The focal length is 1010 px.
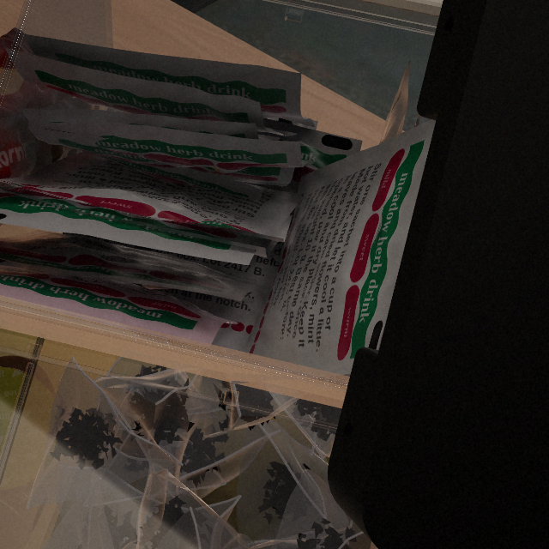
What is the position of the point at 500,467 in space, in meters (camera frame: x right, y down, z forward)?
(0.023, 0.020, 0.104)

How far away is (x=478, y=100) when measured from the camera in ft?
0.327

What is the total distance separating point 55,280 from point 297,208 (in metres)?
0.089

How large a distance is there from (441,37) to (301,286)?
0.557ft

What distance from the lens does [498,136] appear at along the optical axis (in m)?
0.101

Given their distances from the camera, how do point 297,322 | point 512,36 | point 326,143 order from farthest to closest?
point 326,143 > point 297,322 > point 512,36

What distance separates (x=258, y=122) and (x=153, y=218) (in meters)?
0.035

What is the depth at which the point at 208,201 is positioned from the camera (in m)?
0.277

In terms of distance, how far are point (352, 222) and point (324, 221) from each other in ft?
0.056

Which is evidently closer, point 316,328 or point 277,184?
point 316,328

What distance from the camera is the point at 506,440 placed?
0.340 feet

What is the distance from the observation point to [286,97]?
0.262 meters

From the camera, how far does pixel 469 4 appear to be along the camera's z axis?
10.3cm

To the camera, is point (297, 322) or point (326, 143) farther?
point (326, 143)

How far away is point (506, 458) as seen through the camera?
0.104 metres

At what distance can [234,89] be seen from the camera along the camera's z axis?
0.262m

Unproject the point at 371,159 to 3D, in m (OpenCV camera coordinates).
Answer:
(0.027, -0.031, 0.278)
